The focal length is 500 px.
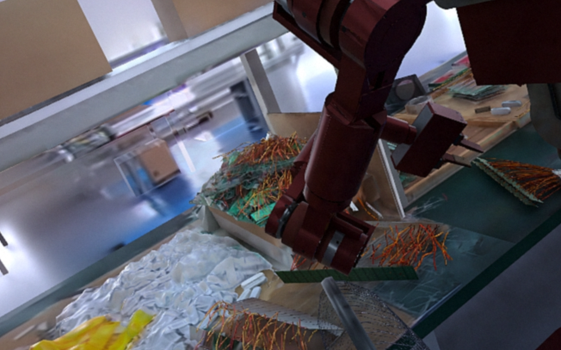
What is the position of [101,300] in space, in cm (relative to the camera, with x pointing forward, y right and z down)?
(128.0, -45.8, 32.2)

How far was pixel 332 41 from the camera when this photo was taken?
0.52 meters

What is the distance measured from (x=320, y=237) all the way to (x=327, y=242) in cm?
1.2

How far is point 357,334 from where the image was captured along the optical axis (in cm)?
40.3

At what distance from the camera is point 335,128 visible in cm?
56.2

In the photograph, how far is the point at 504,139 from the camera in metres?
1.31

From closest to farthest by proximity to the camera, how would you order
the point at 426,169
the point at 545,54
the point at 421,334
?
the point at 545,54 < the point at 421,334 < the point at 426,169

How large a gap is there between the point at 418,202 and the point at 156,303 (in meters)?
0.66

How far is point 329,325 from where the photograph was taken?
87.2 cm

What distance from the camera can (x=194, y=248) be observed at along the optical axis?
1.27 m

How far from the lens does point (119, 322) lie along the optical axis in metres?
1.15

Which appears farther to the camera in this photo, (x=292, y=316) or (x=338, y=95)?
(x=292, y=316)

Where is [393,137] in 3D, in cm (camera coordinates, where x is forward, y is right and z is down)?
(95.2, 21.3, -7.1)

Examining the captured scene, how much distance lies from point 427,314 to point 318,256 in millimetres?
251

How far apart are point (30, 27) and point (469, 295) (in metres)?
0.89

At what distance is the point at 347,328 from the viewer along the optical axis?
0.42 meters

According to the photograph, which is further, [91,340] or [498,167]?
[498,167]
